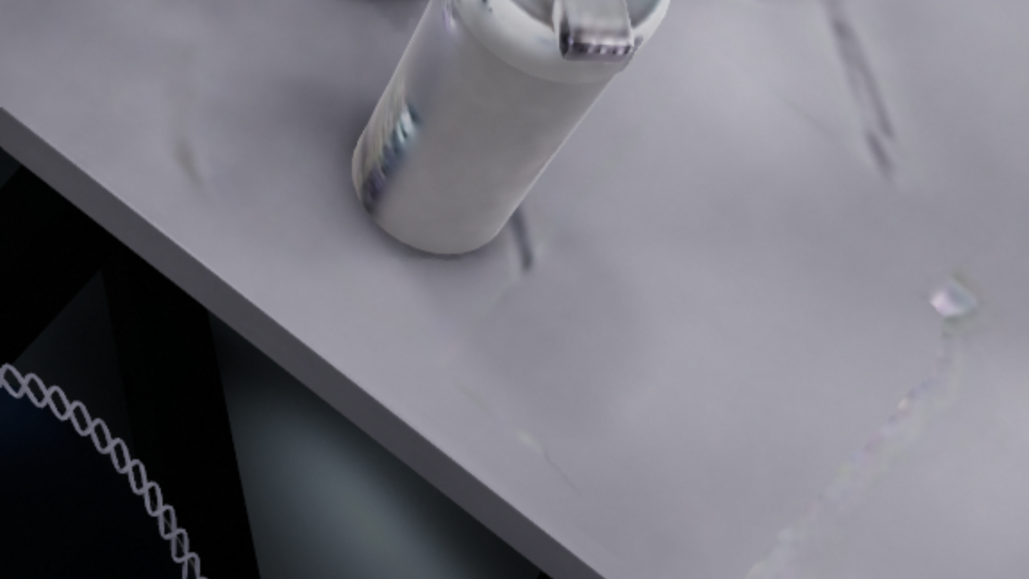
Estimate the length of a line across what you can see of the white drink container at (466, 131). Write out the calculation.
Actual span ≈ 6.8 cm
Opposite edges: (389, 84), (539, 176)
Span in the image = √((539 - 389)² + (176 - 84)²) = 176 px
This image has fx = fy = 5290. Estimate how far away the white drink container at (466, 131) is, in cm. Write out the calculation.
Distance = focal length · actual span / span in the image = 5290 · 6.8 / 176 = 204.4 cm
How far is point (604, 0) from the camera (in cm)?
194.0
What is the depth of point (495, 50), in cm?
195.3
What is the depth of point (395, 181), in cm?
203.8
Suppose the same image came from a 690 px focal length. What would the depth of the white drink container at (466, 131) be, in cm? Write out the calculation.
Distance = focal length · actual span / span in the image = 690 · 6.8 / 176 = 26.7 cm
